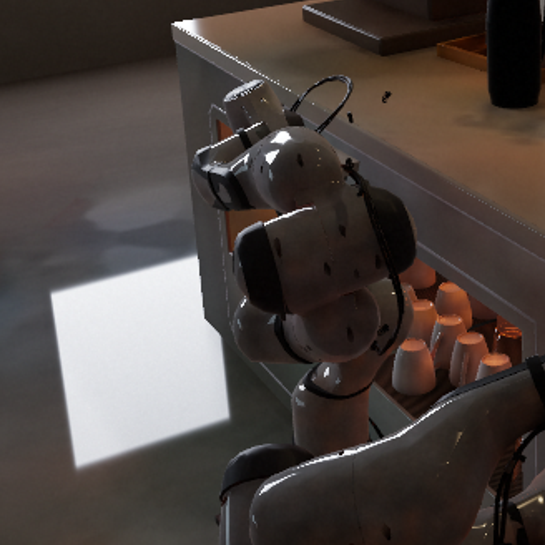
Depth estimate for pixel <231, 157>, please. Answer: About 1.75 m.
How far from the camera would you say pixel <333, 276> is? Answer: About 1.39 m.
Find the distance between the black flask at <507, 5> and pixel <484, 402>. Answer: About 1.11 m.
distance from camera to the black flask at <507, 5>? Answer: About 2.00 m.
